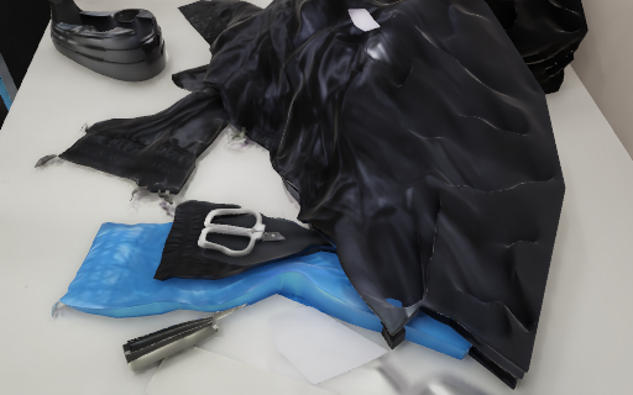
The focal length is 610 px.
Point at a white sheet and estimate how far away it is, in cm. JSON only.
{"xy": [338, 345], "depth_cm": 53.2}
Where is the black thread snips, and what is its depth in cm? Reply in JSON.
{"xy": [172, 341], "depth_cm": 51.8}
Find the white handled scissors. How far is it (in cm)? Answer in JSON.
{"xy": [220, 211], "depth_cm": 62.6}
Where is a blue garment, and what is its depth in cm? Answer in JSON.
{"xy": [319, 278], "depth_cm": 54.2}
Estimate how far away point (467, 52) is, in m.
0.651
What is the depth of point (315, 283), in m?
0.536
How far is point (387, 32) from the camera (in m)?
0.639
